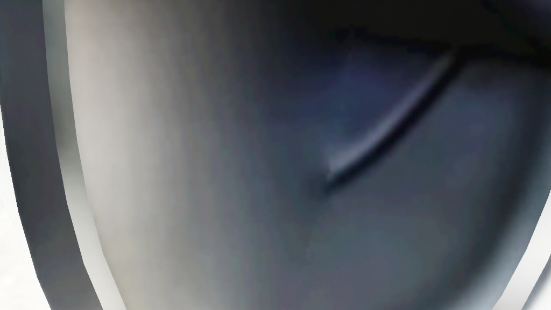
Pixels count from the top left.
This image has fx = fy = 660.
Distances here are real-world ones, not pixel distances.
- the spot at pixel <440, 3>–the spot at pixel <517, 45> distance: 1.3 cm.
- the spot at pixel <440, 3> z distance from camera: 9.1 cm.
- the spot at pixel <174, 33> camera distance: 8.9 cm.
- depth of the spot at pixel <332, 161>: 9.2 cm.
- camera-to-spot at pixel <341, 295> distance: 9.3 cm.
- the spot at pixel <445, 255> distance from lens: 9.4 cm.
